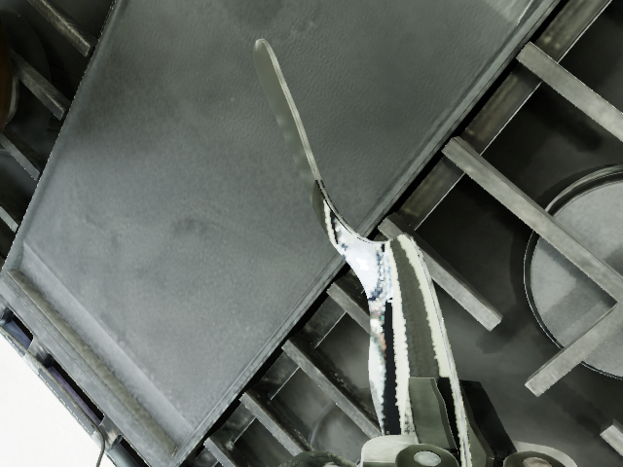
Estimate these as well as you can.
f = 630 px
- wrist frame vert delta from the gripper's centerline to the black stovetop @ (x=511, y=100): 8.4cm up.
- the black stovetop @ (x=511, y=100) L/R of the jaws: Right.
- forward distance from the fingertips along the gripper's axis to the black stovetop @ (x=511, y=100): 19.3cm.
